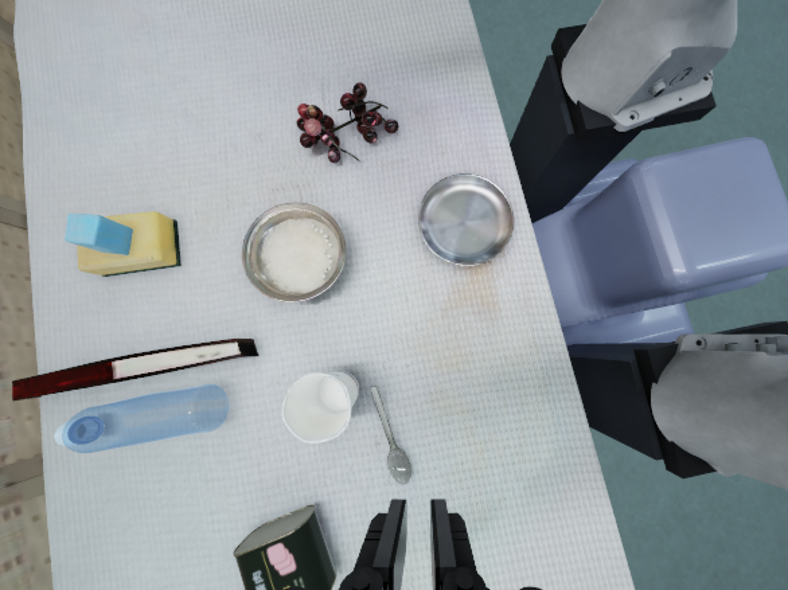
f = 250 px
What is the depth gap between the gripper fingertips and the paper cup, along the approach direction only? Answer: Only counting the approach direction, the paper cup is forward of the fingertip plane by 224 millimeters.
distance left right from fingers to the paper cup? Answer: The off-center distance of the paper cup from the gripper centerline is 129 millimeters left.
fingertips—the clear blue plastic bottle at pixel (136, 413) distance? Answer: The separation between the fingertips and the clear blue plastic bottle at pixel (136, 413) measures 384 millimeters.
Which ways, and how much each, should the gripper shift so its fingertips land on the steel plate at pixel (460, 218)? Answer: The gripper-frame move from the fingertips to the steel plate is 54 millimeters right, 268 millimeters up and 248 millimeters forward.
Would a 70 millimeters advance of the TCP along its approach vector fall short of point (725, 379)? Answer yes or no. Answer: Yes.
